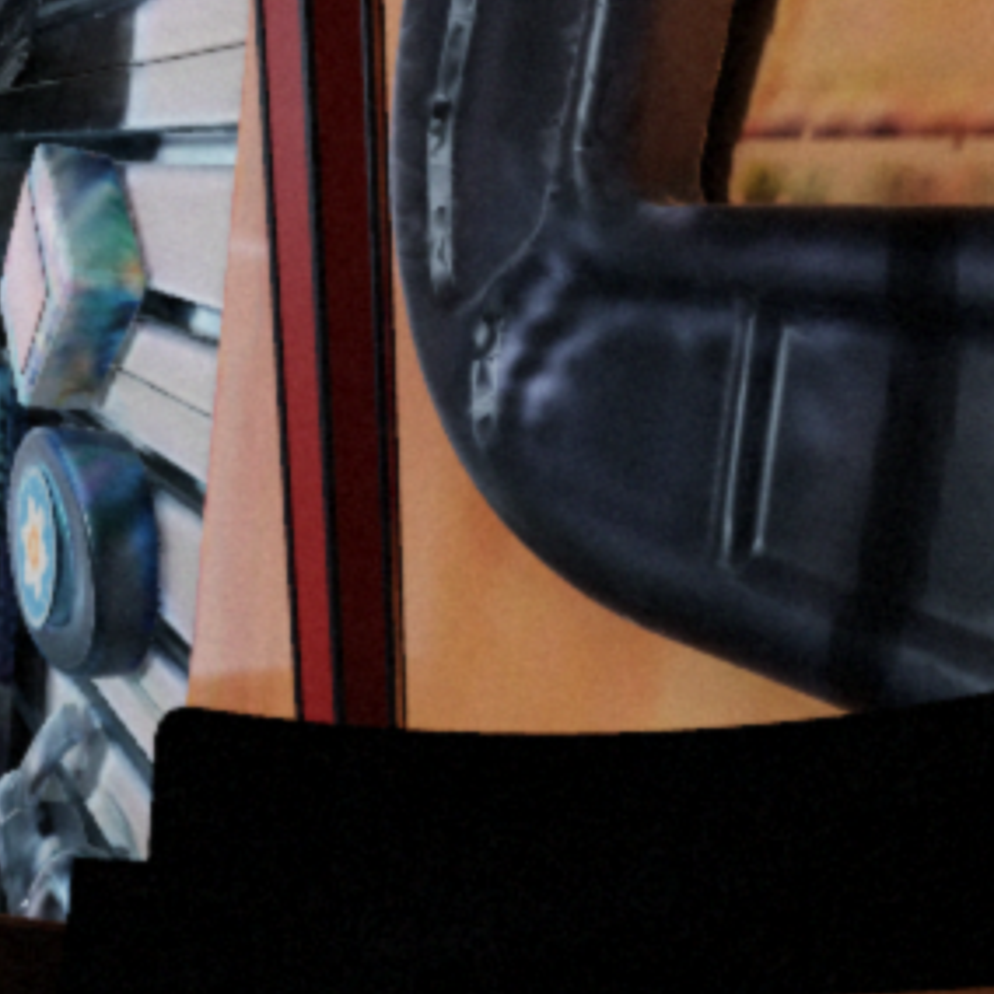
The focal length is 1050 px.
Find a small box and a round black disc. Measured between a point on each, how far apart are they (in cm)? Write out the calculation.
Small box: pixel (78, 260), depth ≈ 29.0 cm
Round black disc: pixel (57, 502), depth ≈ 30.1 cm
Offset across the image ≈ 6.7 cm
Depth offset = 30.1 - 29.0 = 1.1 cm
Total distance = √(offset across the image² + depth offset²) = √(6.7² + 1.1²) = 6.8 cm
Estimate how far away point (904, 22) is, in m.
0.107
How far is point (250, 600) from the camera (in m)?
0.240
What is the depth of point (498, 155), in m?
0.132
